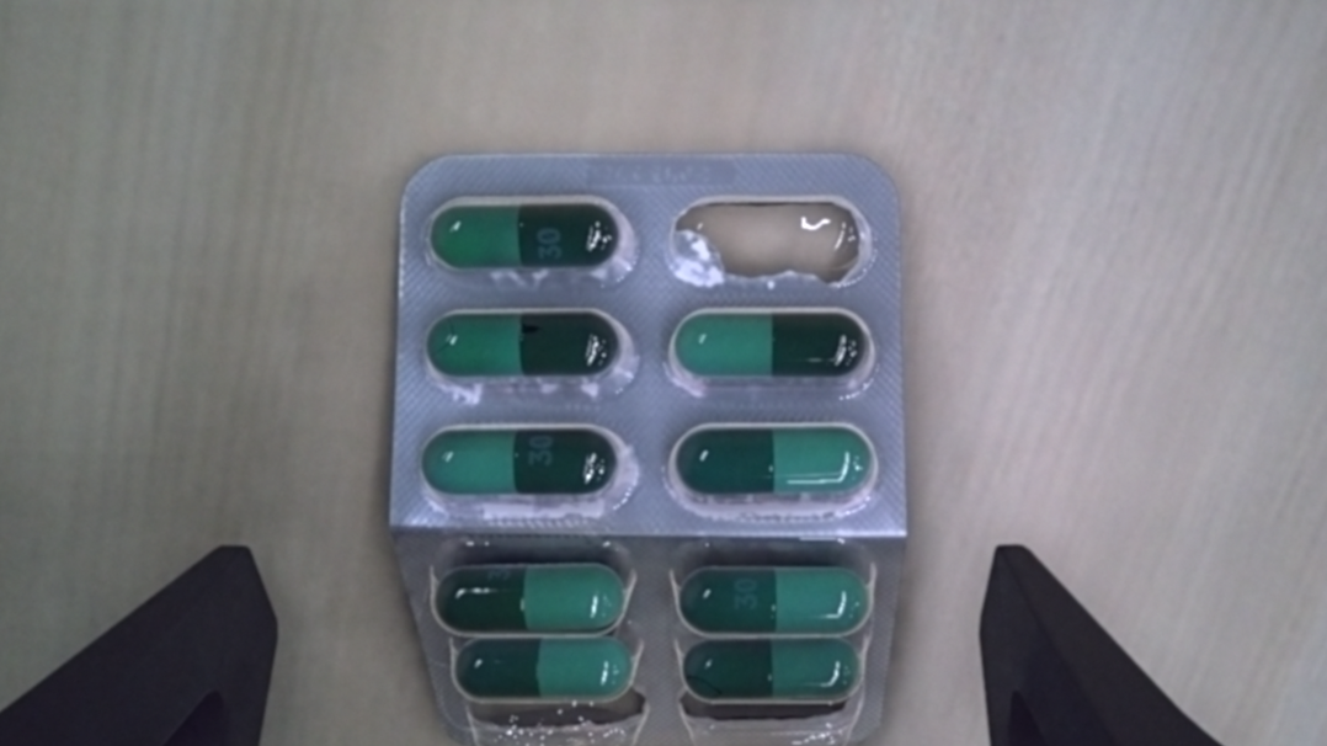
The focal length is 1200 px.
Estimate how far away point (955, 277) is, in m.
0.142
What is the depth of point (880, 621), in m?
0.140
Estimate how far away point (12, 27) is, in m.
0.133
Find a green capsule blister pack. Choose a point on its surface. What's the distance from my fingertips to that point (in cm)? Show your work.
Where the fingertips would meet: pixel (626, 582), depth ≈ 12.9 cm
Green capsule blister pack: pixel (646, 548), depth ≈ 13.1 cm
Ahead = object depth - fingertip depth = 13.1 - 12.9 = 0.2 cm
Right of the fingertips ≈ 0.2 cm
Down from the fingertips ≈ -0.3 cm
Total distance = √(ahead² + right² + down²) = √(0.2² + 0.2² + (-0.3)²) = 0.4 cm
